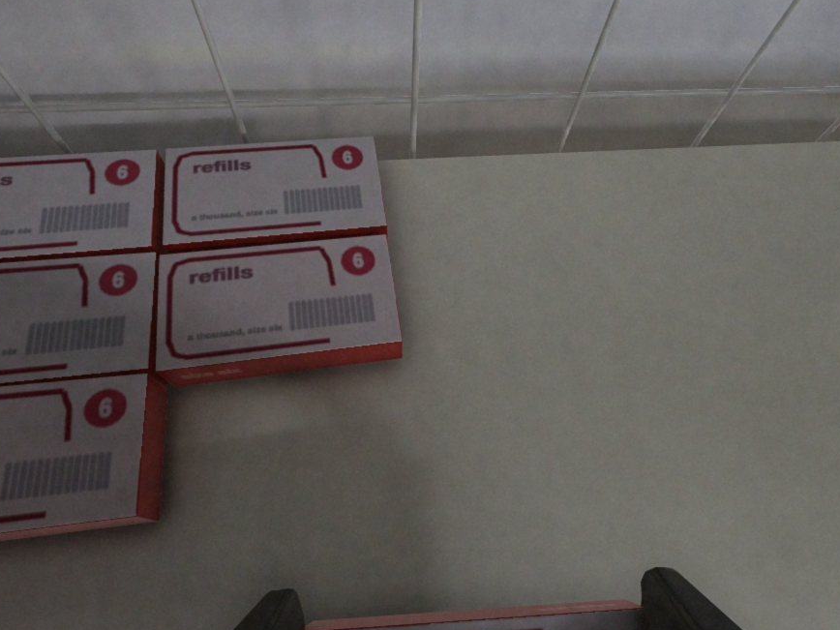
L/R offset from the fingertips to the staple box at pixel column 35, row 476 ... 0.10 m to the left
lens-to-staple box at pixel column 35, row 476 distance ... 0.12 m
